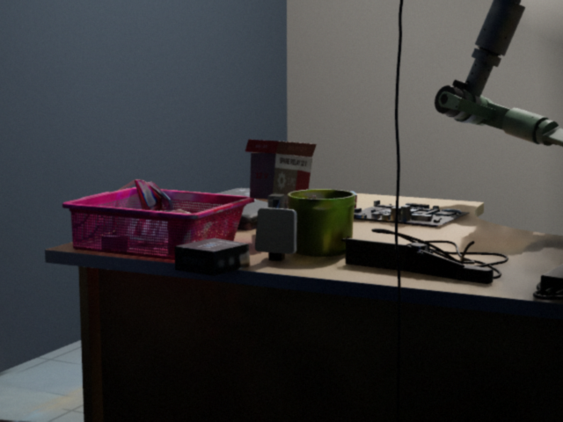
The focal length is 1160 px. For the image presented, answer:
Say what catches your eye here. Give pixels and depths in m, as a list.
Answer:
- long black bar (423,260): 1.955 m
- small black box (216,258): 1.957 m
- dark grey motherboard (411,218): 2.442 m
- pink plastic basket (204,216): 2.082 m
- long black cable (408,238): 2.075 m
- crumpled packet (156,201): 2.282 m

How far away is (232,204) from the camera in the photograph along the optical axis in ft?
7.046

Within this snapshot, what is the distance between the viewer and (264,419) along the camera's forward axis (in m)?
2.119

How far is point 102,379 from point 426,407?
2.213ft

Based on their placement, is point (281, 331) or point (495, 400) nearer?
point (495, 400)

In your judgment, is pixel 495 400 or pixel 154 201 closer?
pixel 495 400

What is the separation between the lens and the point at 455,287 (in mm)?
1865

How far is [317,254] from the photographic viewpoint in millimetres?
2097

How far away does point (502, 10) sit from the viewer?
2603 mm

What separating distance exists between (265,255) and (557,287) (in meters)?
0.569

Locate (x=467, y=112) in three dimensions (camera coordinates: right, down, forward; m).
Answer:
(0.421, -0.224, 2.624)

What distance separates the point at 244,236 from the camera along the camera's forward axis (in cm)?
231.5

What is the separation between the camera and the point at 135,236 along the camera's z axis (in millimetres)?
2107

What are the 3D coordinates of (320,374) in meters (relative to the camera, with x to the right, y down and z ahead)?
(0.069, 0.290, 2.051)

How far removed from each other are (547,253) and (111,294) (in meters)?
0.829

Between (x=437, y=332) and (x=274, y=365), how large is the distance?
1.059 feet

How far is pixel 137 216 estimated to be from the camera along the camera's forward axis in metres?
2.094

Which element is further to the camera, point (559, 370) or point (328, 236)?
point (328, 236)
